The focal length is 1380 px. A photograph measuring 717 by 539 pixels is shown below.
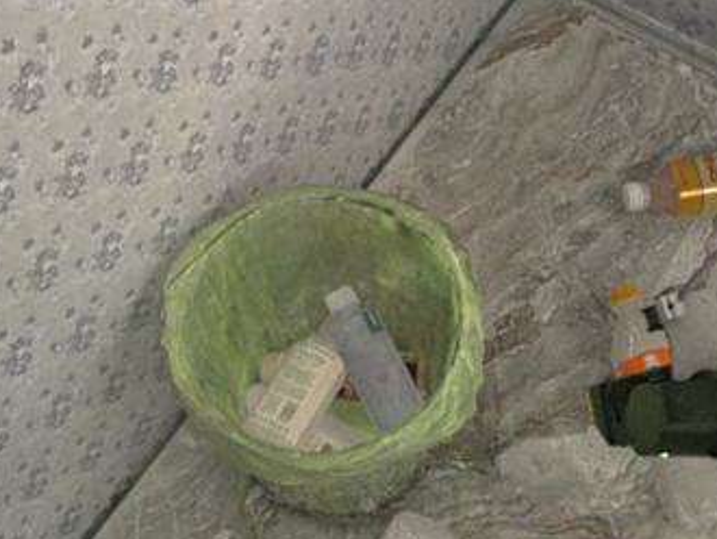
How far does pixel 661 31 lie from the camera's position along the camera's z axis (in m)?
1.700

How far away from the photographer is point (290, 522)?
1.415m

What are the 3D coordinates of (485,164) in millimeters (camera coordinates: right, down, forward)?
(146, -121, 1584)

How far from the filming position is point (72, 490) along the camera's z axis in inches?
53.57

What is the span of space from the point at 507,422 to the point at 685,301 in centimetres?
33.1

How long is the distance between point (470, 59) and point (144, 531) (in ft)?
2.197

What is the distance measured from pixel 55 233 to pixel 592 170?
716 millimetres

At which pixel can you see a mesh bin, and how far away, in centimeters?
[385,507], 141.3 centimeters

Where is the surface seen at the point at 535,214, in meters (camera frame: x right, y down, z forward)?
(0.199, -0.062, 1.553)

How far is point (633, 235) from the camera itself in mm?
1535

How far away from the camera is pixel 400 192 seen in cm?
157.5

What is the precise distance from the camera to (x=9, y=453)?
47.32 inches

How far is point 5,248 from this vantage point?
3.343ft

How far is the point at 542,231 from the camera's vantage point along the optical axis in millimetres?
1543
